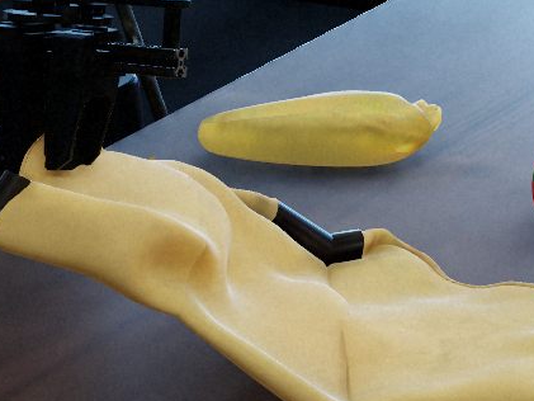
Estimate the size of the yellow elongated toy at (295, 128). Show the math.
Actual span: about 10.7 cm
Endpoints: (199, 128), (437, 128)
Span in pixels = 437 - 199 = 238 px
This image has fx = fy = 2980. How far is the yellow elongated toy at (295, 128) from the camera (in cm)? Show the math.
Depth = focal length * actual span / span in pixels = 2980 * 10.7 / 238 = 134.0 cm
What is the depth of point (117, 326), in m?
1.154
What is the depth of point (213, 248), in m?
1.029
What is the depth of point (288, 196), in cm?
126.5
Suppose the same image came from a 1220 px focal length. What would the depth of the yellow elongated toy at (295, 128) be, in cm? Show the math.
Depth = focal length * actual span / span in pixels = 1220 * 10.7 / 238 = 54.8 cm
